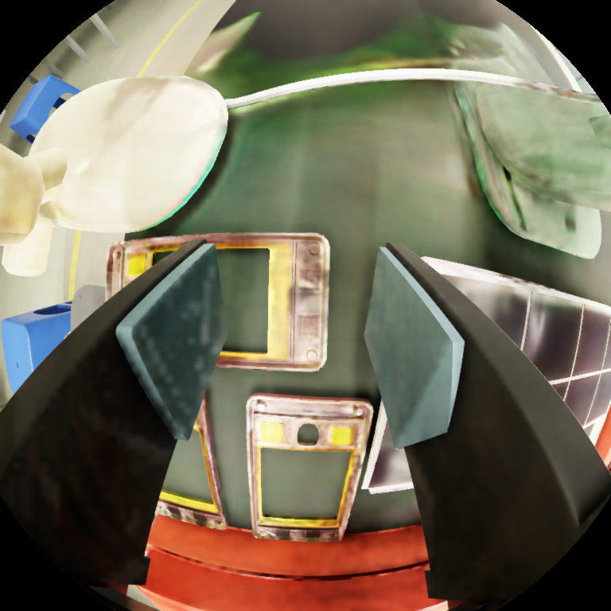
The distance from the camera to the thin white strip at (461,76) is 4.8 centimeters.
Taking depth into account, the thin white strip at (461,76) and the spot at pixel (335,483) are 17.5 centimeters apart.
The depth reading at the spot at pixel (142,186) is 7.0 centimeters.
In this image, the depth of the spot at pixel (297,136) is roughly 8.6 centimeters.
